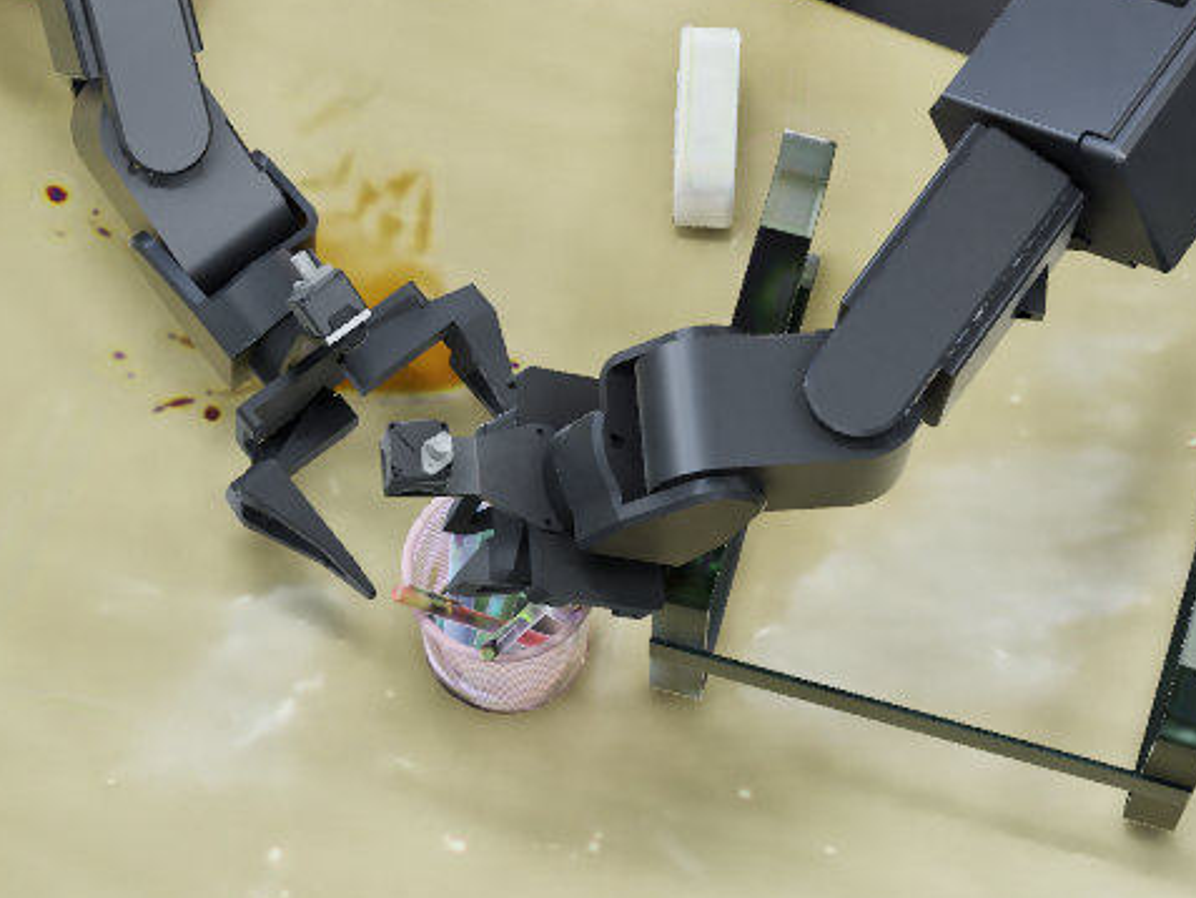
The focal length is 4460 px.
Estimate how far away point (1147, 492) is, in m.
2.147
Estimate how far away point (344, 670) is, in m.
2.092
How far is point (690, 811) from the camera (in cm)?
208.3
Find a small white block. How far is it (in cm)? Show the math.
Pixel: (693, 116)
Opposite edges: (701, 225), (709, 27)
Apparent size = √((709 − 701)² + (225 − 27)²) = 198 px
Real size ≈ 9.5 cm
Depth = focal length × real size ÷ apparent size = 4460 × 9.5 ÷ 198 = 214.0 cm
